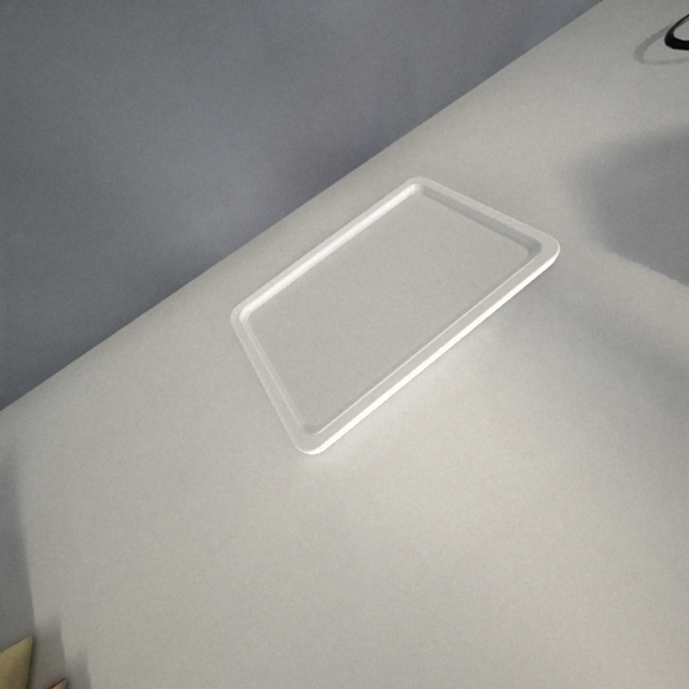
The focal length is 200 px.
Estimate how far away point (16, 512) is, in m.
0.231
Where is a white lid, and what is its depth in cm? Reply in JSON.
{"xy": [313, 312], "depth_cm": 24.1}
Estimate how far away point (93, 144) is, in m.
0.186
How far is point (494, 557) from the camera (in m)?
0.137
